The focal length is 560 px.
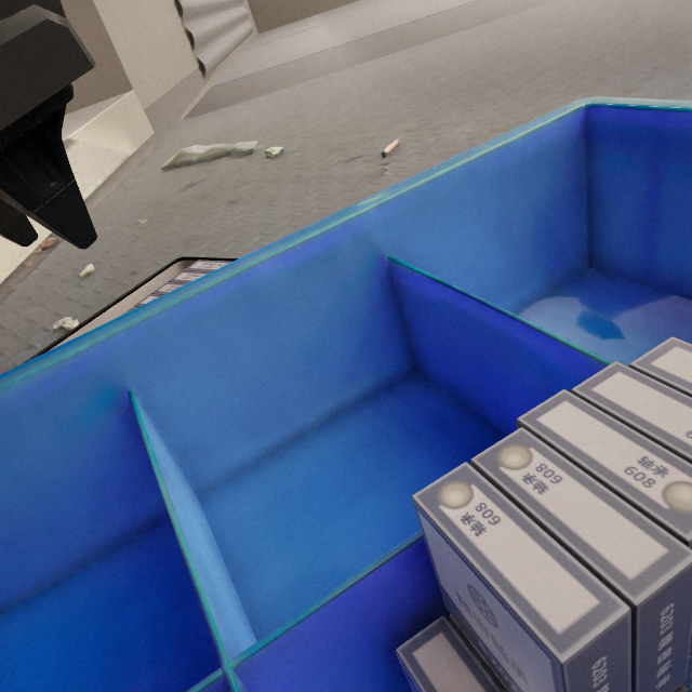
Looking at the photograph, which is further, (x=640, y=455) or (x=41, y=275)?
(x=41, y=275)

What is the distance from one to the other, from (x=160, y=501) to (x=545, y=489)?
206 mm

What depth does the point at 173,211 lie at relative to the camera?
29.55 inches

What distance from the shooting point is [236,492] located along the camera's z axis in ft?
0.902

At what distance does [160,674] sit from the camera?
0.682ft

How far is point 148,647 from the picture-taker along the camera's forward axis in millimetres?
218

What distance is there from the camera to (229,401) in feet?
0.880

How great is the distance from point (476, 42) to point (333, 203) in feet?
2.708

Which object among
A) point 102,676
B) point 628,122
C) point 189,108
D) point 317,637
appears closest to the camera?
point 317,637

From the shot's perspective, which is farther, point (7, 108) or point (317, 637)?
point (7, 108)

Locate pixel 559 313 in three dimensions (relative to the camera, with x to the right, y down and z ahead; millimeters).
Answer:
(123, -19, 322)

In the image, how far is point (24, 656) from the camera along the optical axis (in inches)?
9.09

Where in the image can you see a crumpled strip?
[223,149]

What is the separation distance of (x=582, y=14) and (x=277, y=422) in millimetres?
1196

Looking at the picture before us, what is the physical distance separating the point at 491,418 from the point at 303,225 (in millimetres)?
361

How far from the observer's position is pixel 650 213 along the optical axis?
0.973 feet

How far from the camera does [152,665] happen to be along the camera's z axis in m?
0.212

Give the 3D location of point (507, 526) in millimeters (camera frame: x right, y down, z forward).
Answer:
(33, 36, 113)
